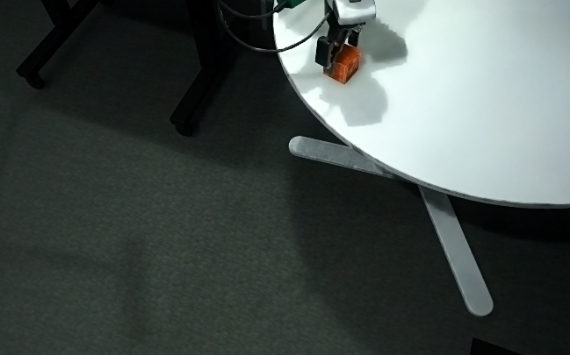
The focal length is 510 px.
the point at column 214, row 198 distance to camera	1.77 meters
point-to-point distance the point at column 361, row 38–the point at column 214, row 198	0.86 meters
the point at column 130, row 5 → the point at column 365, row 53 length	1.56 meters
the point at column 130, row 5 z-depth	2.28 meters
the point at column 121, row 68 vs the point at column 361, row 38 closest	the point at column 361, row 38
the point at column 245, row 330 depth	1.54 meters
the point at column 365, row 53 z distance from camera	1.09 meters
